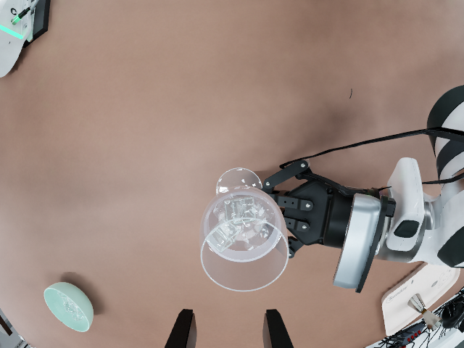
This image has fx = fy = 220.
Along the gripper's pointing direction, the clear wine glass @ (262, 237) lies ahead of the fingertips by 9.8 cm.
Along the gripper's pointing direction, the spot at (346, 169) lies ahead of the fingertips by 24.2 cm.
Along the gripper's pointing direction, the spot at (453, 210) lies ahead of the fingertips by 2.0 cm.
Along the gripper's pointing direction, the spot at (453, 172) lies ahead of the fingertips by 3.3 cm.
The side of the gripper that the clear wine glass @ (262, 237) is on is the right.
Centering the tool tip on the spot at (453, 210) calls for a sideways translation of 18.7 cm right.
